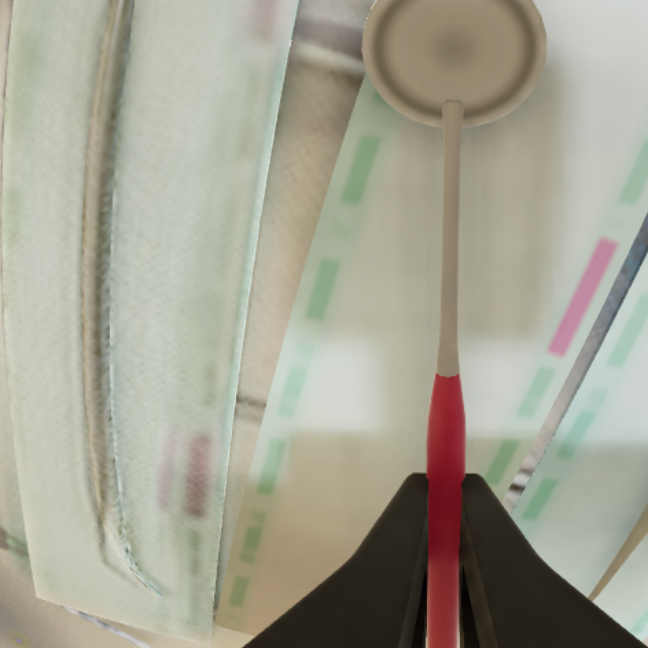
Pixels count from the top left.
The z-distance from the camera to the pale green pouch @ (120, 461) is 15 centimeters.
Of the red handled dental mirror @ (440, 50) and the spot at pixel (37, 526), the lower depth value goes to the red handled dental mirror @ (440, 50).
Measured in 3D, the distance from the pale green pouch @ (120, 461) to the red handled dental mirror @ (440, 50) is 11 centimeters.
